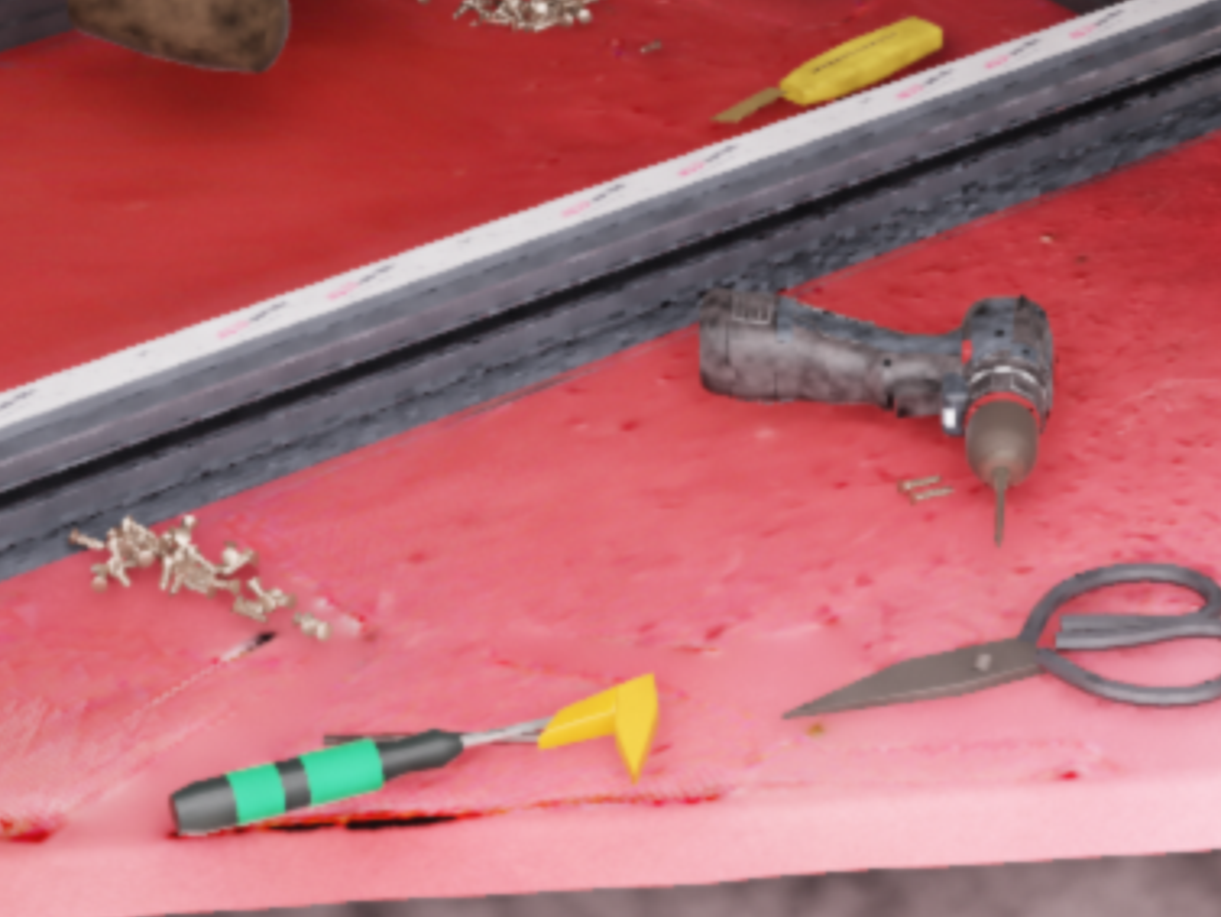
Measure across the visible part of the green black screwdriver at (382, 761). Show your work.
Real size ≈ 18.2 cm
Opposite edges: (171, 814), (550, 720)
Size in pixels = √((550 - 171)² + (814 - 720)²) = 390 px
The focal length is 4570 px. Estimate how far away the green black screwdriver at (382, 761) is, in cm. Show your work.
Depth = focal length · real size / size in pixels = 4570 · 18.2 / 390 = 213.3 cm
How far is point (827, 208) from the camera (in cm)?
246.8
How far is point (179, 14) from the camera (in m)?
2.525
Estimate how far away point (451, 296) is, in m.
2.340
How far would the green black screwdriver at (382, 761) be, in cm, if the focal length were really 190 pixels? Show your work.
Depth = focal length · real size / size in pixels = 190 · 18.2 / 390 = 8.9 cm
